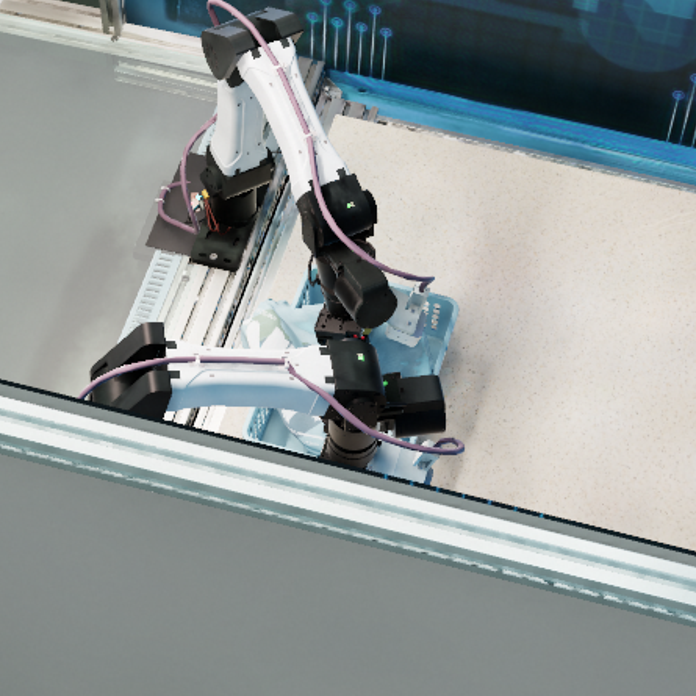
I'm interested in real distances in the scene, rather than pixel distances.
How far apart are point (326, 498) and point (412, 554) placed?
71mm

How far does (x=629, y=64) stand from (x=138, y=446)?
4.984 ft

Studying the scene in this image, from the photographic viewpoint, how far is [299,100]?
2.21m

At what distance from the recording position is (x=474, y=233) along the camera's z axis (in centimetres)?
262.0

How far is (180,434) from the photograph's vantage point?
1.31 meters

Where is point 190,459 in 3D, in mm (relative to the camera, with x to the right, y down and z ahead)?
(-110, 78, 1300)

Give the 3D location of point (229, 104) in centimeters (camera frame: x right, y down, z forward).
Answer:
(-15.0, -30.6, 235.9)

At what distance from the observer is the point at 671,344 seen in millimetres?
2518

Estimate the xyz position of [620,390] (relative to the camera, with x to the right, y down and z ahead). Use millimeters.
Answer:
(360, 56, 2472)

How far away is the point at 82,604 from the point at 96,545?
0.376ft

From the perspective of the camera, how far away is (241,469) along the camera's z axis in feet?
4.23

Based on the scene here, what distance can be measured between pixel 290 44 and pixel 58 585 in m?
0.88

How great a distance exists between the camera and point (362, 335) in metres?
2.32

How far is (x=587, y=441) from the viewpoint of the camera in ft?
7.95

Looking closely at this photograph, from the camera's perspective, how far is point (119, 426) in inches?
51.40

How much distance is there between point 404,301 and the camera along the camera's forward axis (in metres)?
2.33
